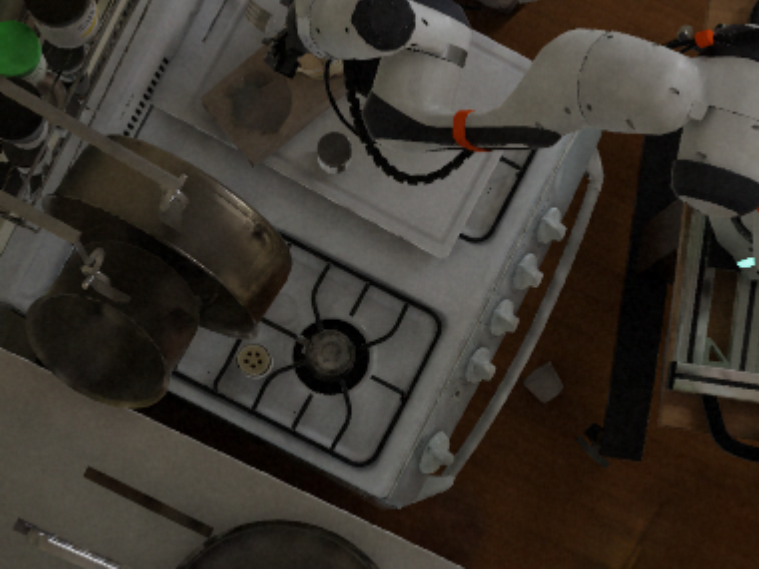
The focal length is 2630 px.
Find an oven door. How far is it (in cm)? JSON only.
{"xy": [452, 470], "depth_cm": 361.6}
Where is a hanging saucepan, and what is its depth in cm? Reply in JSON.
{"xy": [148, 300], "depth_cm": 256.4}
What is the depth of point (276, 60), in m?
3.196
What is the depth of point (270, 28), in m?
3.340
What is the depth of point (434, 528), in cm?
435.9
